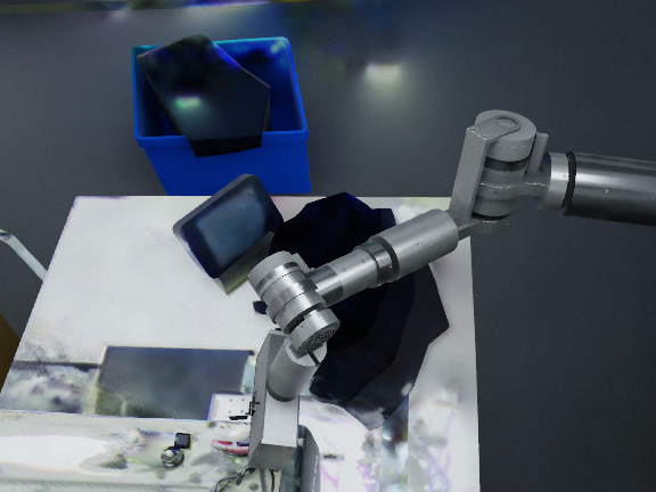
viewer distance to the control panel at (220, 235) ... 1.58 metres
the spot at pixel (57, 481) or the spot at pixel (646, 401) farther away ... The spot at pixel (646, 401)
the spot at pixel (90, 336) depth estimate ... 1.59 metres
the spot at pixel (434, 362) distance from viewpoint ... 1.48 metres
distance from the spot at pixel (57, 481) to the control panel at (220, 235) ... 0.63 metres
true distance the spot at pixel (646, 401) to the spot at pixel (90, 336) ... 1.76 metres
